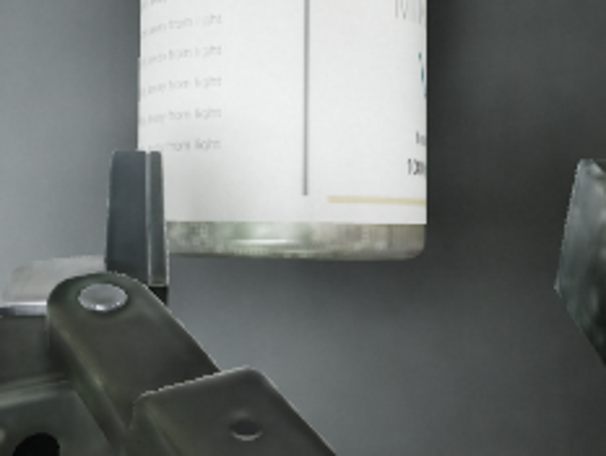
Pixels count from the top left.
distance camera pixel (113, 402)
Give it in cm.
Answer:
In this image, the depth of pixel (113, 402) is roughly 10.7 centimeters.
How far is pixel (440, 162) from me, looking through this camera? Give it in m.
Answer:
Relative to the camera, pixel (440, 162) sits at a depth of 0.241 meters.
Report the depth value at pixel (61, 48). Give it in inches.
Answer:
Measured from the camera, pixel (61, 48) is 9.1 inches away.
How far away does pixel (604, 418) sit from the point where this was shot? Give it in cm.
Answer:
The camera is separated from pixel (604, 418) by 24.6 centimeters.
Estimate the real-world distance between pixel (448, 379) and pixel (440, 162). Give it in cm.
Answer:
The vector from pixel (448, 379) to pixel (440, 162) has a length of 4.3 centimeters.
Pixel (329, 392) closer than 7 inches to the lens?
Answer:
no
